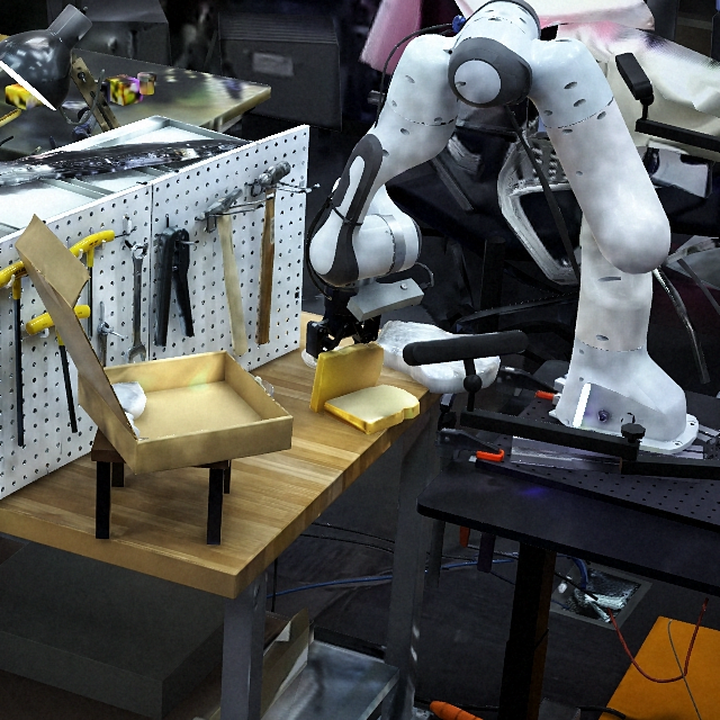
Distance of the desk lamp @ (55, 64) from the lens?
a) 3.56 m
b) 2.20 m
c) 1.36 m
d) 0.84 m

a) 3.56 m

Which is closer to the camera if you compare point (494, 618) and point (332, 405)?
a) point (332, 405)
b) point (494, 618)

a) point (332, 405)

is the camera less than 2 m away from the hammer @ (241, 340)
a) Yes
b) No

b) No

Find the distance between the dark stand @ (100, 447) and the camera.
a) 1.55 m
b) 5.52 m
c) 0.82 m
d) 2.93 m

d) 2.93 m

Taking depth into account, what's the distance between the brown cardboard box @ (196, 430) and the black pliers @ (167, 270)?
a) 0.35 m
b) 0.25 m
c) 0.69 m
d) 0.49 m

a) 0.35 m

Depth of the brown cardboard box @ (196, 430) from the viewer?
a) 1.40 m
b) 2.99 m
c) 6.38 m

b) 2.99 m

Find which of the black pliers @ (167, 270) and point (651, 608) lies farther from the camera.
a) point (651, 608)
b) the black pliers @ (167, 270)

a) point (651, 608)

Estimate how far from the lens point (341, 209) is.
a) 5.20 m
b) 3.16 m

b) 3.16 m

